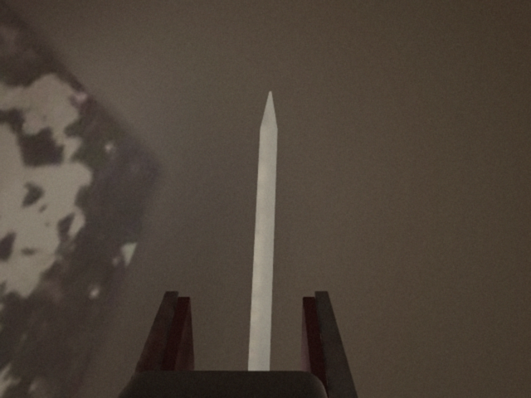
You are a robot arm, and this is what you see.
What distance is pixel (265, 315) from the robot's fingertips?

1.6 centimeters

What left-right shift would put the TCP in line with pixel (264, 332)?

0.4 centimeters right

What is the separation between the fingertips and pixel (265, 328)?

1.4 centimeters

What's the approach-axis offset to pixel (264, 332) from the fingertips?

1.0 centimeters

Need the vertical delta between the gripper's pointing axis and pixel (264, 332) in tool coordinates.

0.8 centimeters down

